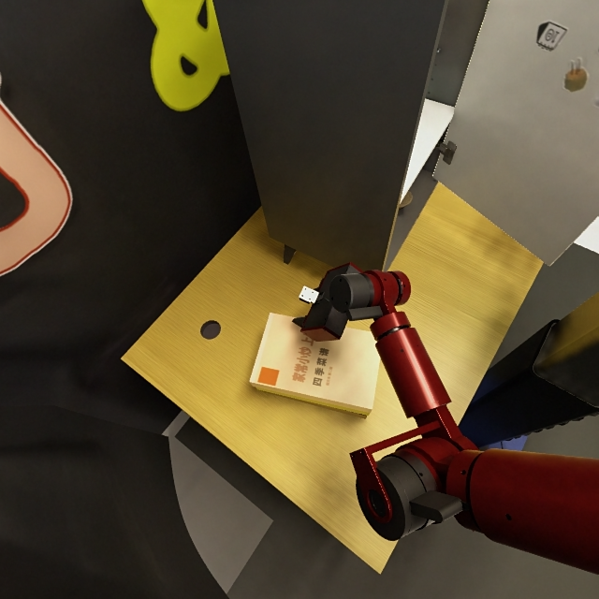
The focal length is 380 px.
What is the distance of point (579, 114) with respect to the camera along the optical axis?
641 mm

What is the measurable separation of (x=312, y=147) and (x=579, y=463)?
1.804ft

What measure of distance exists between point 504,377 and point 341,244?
590 millimetres

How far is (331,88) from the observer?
52.5 centimetres

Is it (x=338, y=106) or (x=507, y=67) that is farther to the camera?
(x=507, y=67)

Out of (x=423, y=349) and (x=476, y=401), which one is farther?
(x=476, y=401)

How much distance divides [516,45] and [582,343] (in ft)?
1.779

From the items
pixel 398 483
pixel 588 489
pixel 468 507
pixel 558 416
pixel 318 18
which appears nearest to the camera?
pixel 588 489

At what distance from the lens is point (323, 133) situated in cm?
60.1

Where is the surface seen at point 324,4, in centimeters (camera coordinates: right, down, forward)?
(2.9, -34.0, 43.9)

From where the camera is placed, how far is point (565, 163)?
70.8 cm

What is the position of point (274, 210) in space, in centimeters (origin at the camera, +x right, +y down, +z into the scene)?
(-5.7, -20.4, 86.9)

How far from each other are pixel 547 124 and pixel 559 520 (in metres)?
0.679

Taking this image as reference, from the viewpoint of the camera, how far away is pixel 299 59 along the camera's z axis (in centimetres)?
51.5

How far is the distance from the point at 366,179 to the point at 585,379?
60.4 centimetres

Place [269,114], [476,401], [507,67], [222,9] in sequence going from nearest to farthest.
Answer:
1. [222,9]
2. [269,114]
3. [507,67]
4. [476,401]

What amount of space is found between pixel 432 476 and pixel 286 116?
1.811 feet

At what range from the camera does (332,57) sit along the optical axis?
1.599ft

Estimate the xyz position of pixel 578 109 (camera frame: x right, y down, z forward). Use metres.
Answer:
(0.467, -0.319, 0.638)

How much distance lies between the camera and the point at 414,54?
431 millimetres

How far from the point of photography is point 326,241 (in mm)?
861

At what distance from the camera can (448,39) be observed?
75.2 centimetres

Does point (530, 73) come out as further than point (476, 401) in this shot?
No
